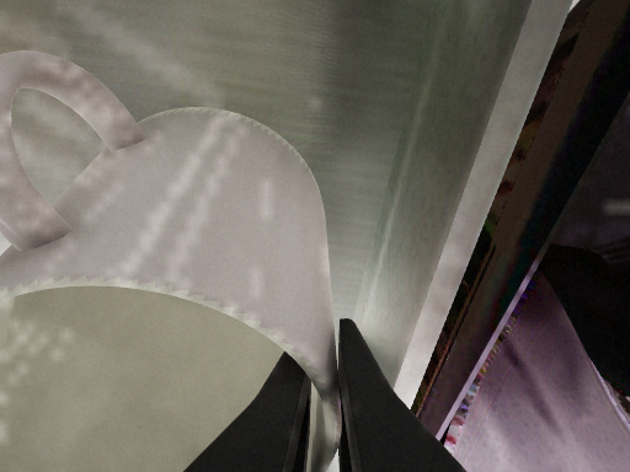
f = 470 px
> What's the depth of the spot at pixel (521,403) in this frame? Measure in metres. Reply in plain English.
Relative to the camera, the spot at pixel (521,403) sits at a depth of 0.429 m.
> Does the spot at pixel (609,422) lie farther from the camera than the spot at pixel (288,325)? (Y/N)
Y.
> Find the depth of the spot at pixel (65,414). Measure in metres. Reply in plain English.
The camera is separated from the spot at pixel (65,414) by 0.126 m.
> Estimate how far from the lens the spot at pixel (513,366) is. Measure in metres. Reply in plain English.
The spot at pixel (513,366) appears at a camera distance of 0.458 m.
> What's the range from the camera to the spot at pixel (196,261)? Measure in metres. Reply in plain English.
The scene depth at the spot at pixel (196,261) is 0.081 m.
